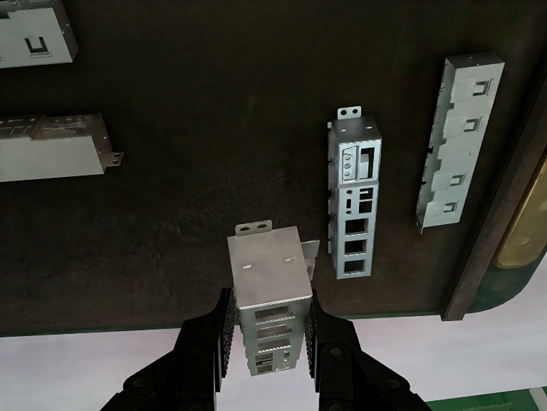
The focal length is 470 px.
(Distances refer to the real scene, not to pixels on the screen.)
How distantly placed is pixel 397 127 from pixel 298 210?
9.1 centimetres

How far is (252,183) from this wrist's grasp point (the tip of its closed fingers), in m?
0.127

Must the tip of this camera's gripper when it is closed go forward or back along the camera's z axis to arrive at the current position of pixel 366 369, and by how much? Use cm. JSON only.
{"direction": "back", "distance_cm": 6.0}

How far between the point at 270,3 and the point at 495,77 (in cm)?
13.1

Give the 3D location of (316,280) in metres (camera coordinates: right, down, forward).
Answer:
(0.036, 0.063, 0.399)

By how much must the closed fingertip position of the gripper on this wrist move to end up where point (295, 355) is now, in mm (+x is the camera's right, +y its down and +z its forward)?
(12, 30, 20)

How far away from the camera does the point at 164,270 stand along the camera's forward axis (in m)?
0.375

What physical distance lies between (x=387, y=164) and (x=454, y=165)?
1.66 inches

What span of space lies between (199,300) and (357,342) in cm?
26.1

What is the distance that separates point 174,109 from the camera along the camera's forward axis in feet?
0.914

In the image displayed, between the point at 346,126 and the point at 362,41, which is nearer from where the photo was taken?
the point at 362,41

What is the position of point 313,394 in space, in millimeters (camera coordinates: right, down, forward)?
(62, 294, 738)

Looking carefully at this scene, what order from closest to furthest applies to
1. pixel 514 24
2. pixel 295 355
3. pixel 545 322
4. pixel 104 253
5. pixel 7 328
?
pixel 295 355 < pixel 514 24 < pixel 104 253 < pixel 7 328 < pixel 545 322

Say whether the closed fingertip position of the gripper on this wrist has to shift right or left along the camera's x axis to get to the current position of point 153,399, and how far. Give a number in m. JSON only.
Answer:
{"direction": "left", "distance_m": 0.034}

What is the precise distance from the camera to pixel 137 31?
0.808 ft

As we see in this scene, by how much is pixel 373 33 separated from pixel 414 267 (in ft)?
0.698

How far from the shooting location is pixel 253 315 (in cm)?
16.6

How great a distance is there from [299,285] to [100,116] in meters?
0.174

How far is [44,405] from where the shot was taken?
71.0 cm

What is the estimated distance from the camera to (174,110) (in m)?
0.279

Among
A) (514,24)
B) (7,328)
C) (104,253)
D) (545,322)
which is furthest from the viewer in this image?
(545,322)

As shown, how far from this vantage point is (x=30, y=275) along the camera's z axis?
36.7 cm

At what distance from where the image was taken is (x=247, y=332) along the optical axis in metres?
0.183

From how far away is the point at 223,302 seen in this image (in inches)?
7.43

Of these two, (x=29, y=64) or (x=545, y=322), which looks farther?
(x=545, y=322)

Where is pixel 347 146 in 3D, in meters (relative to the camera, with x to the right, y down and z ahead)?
(0.043, -0.034, 0.274)

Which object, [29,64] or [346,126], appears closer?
[29,64]
